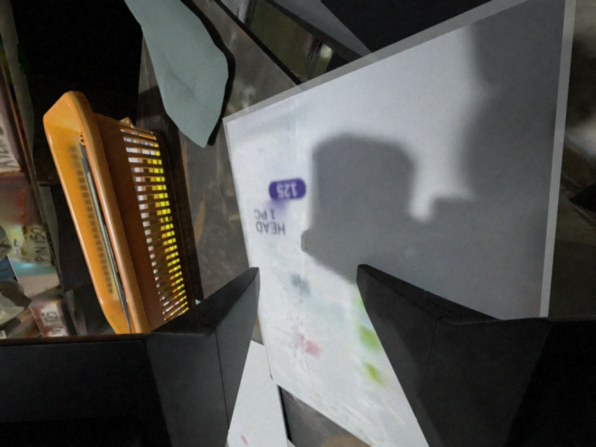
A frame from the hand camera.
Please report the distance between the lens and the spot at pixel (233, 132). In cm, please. 14.5 cm.
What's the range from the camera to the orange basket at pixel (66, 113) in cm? 18.3 cm.
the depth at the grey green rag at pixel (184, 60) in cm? 14.4 cm.
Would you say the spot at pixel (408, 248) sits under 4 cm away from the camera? Nope.
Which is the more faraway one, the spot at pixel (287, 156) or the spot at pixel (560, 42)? The spot at pixel (287, 156).
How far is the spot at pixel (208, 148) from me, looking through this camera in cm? 17.2 cm.
